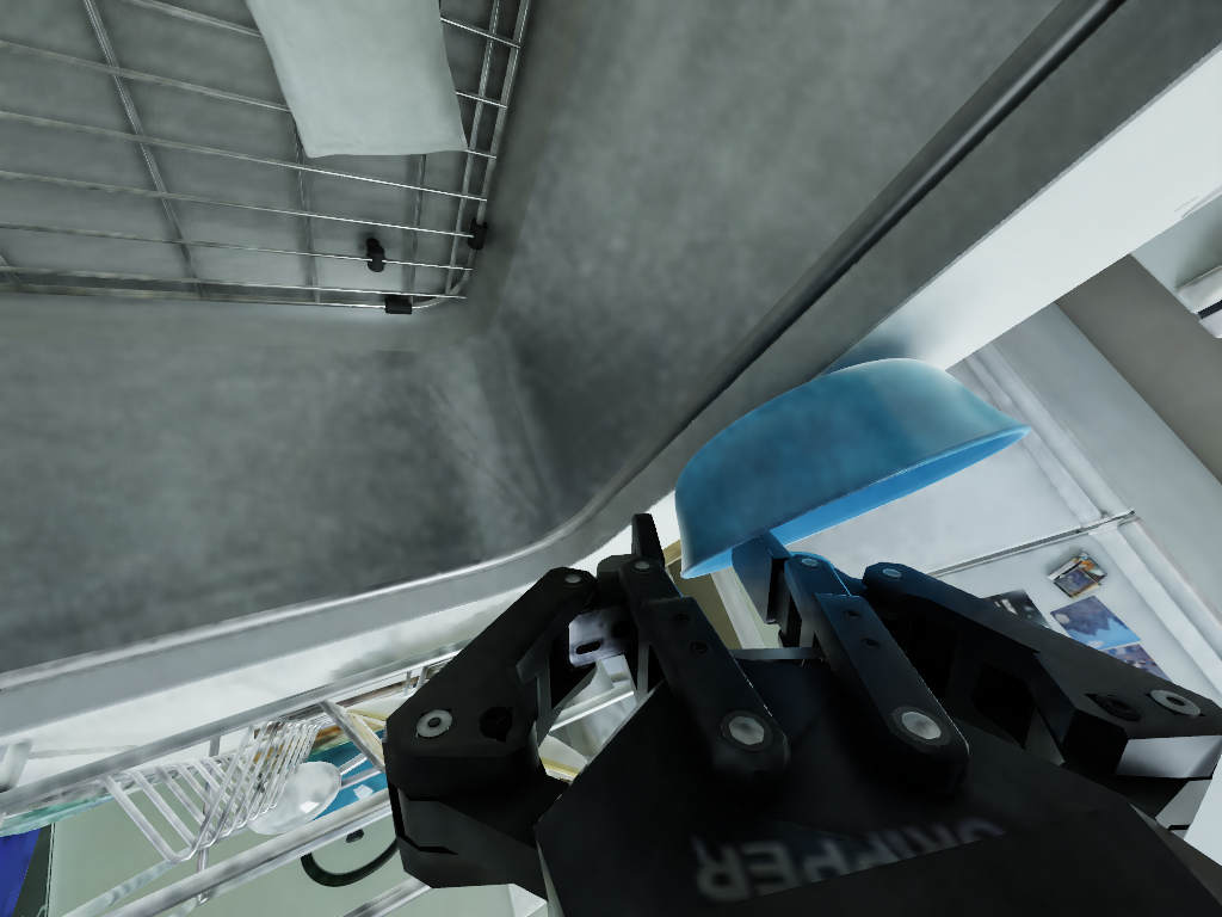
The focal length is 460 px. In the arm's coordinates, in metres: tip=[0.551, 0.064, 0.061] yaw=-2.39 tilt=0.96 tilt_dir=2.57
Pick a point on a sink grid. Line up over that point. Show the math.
Sink grid: pixel (477, 235)
Where the gripper would land: (683, 519)
Offset right in the picture ≈ -0.036 m
Offset up in the picture ≈ -0.062 m, ignoring height (the point only appears above the landing spot because of the viewpoint)
Picture right, in the arm's axes = (cos(yaw), sin(yaw)) = (cos(-2.39), sin(-2.39)) = (-0.731, -0.683)
Picture up, in the arm's axes = (-sin(yaw), cos(yaw)) = (0.683, -0.731)
Move = offset right * picture right + offset up * picture up = -0.036 * (-0.731, -0.683) + (-0.062) * (0.683, -0.731) = (-0.016, 0.070) m
Goal = tip + move = (0.551, 0.064) + (-0.016, 0.070) = (0.535, 0.134) m
Length of the move = sqrt((-0.016)^2 + 0.070^2) = 0.072 m
Lined up already (within 0.02 m)? 0.072 >= 0.02, so no
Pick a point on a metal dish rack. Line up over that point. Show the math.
Metal dish rack: pixel (43, 791)
Where the gripper would land: (683, 519)
Offset right in the picture ≈ -0.288 m
Offset up in the picture ≈ -0.076 m
Picture right, in the arm's axes = (cos(yaw), sin(yaw)) = (cos(-2.39), sin(-2.39)) = (-0.731, -0.683)
Picture up, in the arm's axes = (-sin(yaw), cos(yaw)) = (0.683, -0.731)
Move = offset right * picture right + offset up * picture up = -0.288 * (-0.731, -0.683) + (-0.076) * (0.683, -0.731) = (0.159, 0.252) m
Goal = tip + move = (0.551, 0.064) + (0.159, 0.252) = (0.710, 0.316) m
Length of the move = sqrt(0.159^2 + 0.252^2) = 0.298 m
Lined up already (within 0.02 m)? 0.298 >= 0.02, so no
